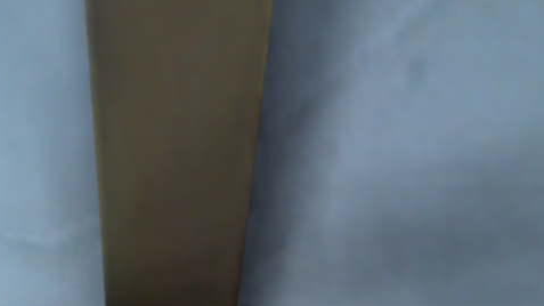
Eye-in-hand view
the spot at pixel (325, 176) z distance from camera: 93 mm.
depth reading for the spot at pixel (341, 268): 101 mm.
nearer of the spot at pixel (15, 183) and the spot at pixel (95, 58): The spot at pixel (95, 58).
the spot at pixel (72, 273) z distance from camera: 104 mm.
